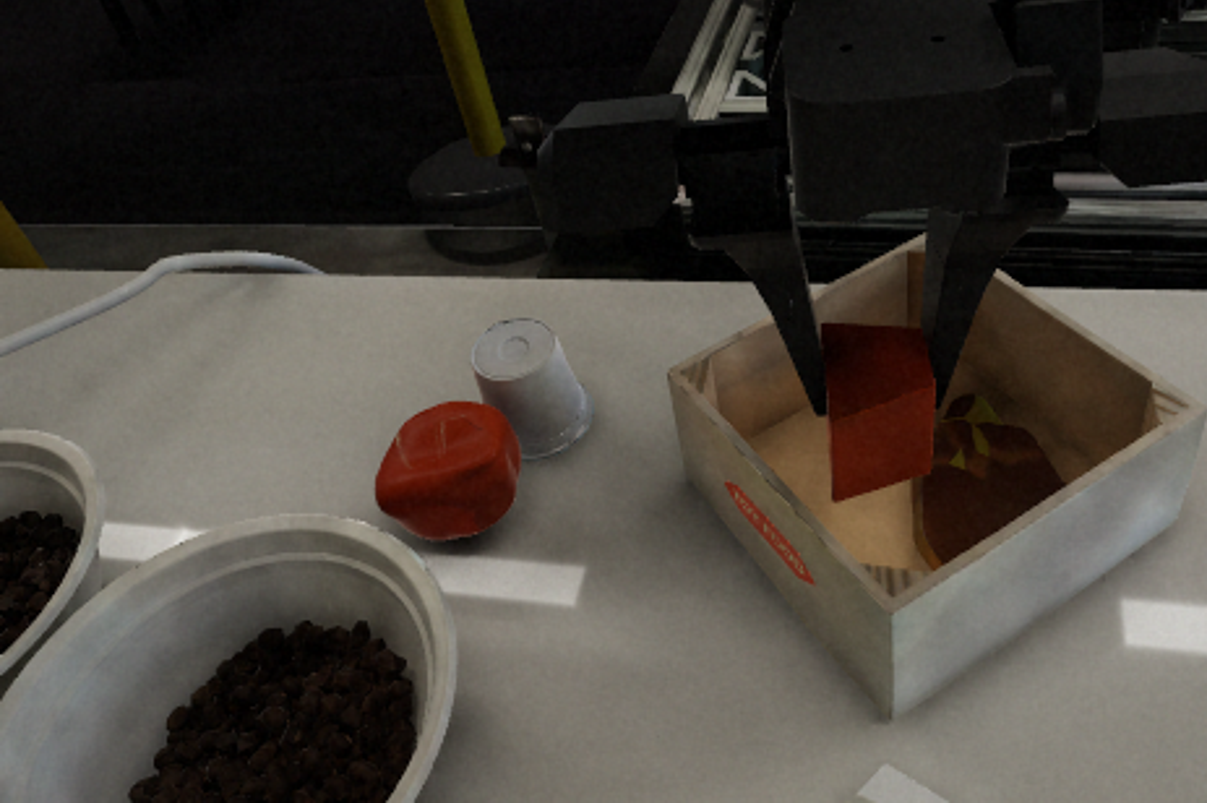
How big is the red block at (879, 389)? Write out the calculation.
Real size ≈ 5.1 cm
Endpoints: (876, 326), (885, 487)
Size in the image = √((885 − 876)² + (487 − 326)²) = 161 px
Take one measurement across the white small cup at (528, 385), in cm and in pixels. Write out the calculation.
Real size ≈ 6.1 cm
Endpoints: (494, 326), (565, 448)
Size in the image = √((565 − 494)² + (448 − 326)²) = 141 px
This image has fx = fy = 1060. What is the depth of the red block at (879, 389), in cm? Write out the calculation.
Depth = focal length × real size / size in the image = 1060 × 5.1 / 161 = 33.6 cm
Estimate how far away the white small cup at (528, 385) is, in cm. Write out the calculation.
Depth = focal length × real size / size in the image = 1060 × 6.1 / 141 = 45.9 cm
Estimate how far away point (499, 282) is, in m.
0.558
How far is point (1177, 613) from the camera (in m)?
0.359
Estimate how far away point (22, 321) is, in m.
0.601
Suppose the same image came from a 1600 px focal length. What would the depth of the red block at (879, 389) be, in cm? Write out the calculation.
Depth = focal length × real size / size in the image = 1600 × 5.1 / 161 = 50.7 cm
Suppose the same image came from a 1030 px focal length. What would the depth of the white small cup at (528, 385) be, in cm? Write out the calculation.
Depth = focal length × real size / size in the image = 1030 × 6.1 / 141 = 44.6 cm
